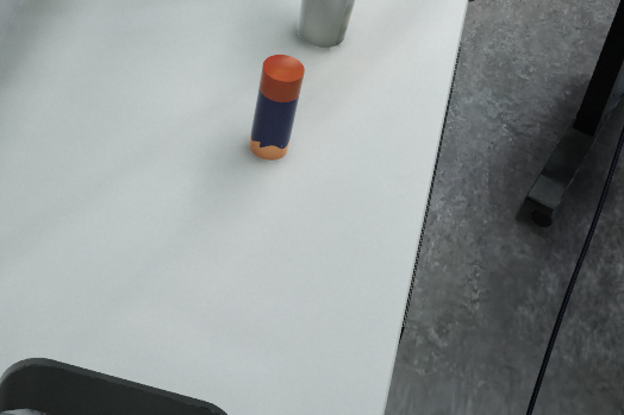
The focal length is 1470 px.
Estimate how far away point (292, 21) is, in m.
2.105
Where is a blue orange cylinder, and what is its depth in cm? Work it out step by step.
Location: (270, 139)
Edge pixels: (265, 159), (286, 54)
Apparent size = √((286 - 265)² + (159 - 54)²) = 107 px
True size ≈ 14.3 cm
Depth = focal length × true size / apparent size = 1470 × 14.3 / 107 = 196.5 cm
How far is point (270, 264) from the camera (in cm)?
176.1
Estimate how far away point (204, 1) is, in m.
2.116
